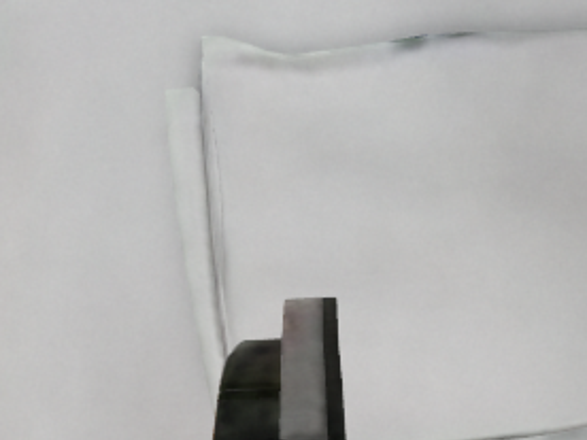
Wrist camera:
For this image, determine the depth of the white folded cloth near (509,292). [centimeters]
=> Approximately 43.1 centimeters.
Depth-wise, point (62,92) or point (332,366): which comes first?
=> Point (332,366).
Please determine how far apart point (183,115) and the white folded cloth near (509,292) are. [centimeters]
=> Approximately 12.1 centimeters.
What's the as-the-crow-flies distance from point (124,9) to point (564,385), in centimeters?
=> Approximately 19.1 centimeters.
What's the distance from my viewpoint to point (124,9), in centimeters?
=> Approximately 40.7 centimeters.
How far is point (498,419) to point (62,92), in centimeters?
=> Approximately 18.1 centimeters.
